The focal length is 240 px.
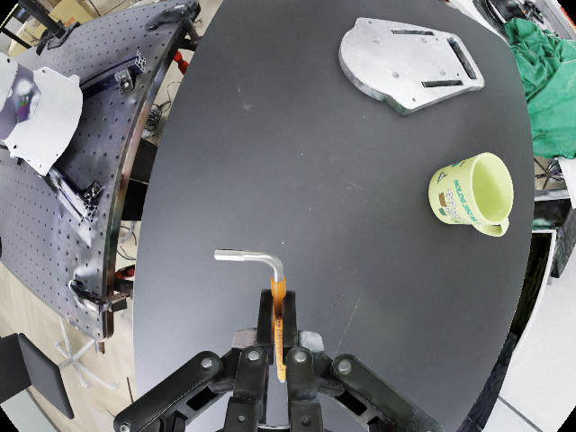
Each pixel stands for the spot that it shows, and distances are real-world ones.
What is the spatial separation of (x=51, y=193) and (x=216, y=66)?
0.39 metres

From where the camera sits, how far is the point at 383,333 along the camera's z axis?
0.29 meters

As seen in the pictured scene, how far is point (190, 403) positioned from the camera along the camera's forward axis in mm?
79

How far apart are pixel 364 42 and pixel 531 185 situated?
428 mm

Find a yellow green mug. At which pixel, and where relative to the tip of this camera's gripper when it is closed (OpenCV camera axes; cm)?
[474,193], offset (28.6, -8.3, 14.7)

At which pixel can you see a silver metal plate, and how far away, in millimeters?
(386, 64), 284 millimeters

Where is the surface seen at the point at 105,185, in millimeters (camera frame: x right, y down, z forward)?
(-279, -46, 288)

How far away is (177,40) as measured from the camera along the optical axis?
311 mm

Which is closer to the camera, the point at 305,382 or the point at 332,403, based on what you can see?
the point at 305,382

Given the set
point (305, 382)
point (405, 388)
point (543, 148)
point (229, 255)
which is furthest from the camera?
point (543, 148)

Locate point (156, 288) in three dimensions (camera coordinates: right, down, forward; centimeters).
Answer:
(-19.3, 10.6, 30.0)

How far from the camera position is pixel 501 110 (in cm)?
30.1

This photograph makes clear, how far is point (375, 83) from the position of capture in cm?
28.3

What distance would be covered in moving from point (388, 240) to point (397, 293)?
7.8 centimetres

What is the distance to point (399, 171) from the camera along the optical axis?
0.985 feet

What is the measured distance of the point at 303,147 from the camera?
0.30 metres

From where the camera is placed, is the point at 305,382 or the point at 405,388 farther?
the point at 405,388

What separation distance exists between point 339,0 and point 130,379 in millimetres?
1993

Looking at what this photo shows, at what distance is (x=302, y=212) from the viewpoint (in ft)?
0.98
